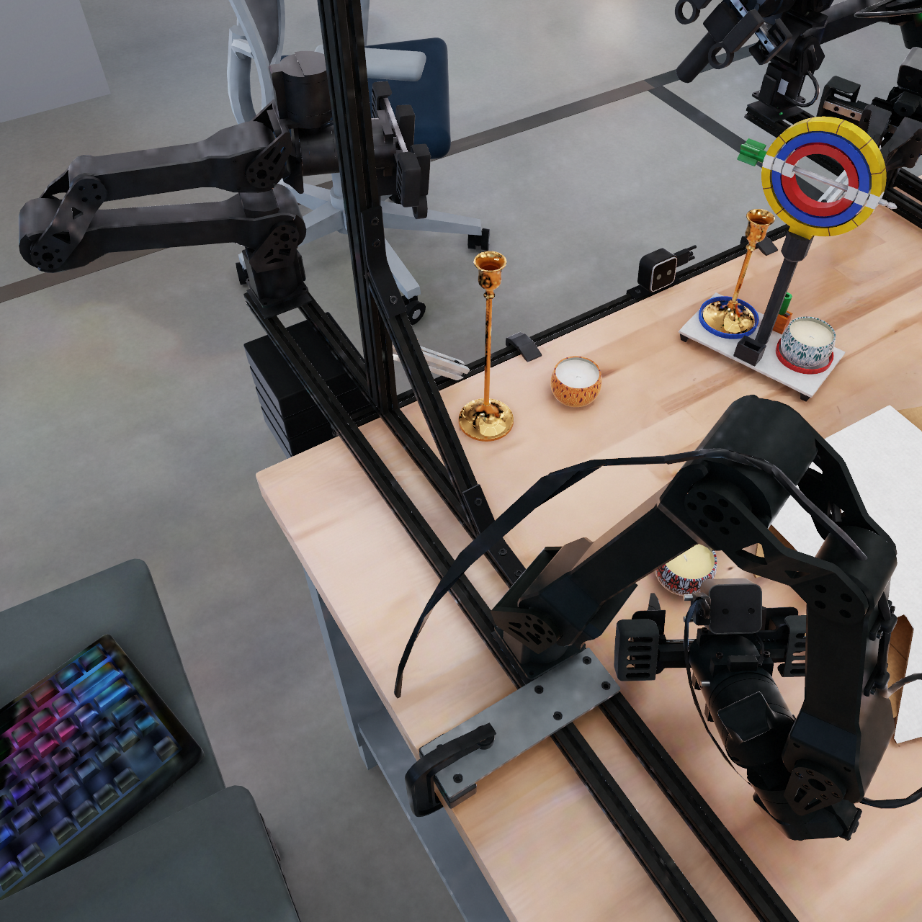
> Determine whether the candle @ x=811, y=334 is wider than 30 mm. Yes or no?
Yes
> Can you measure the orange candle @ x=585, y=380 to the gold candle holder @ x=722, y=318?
~217 mm
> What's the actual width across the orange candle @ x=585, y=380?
~62 mm
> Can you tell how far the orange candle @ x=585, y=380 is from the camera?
~1024 mm
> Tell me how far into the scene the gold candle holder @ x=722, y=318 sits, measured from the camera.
~1092 mm
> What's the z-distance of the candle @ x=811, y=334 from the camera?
~1048 mm
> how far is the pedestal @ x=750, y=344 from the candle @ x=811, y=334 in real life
~75 mm
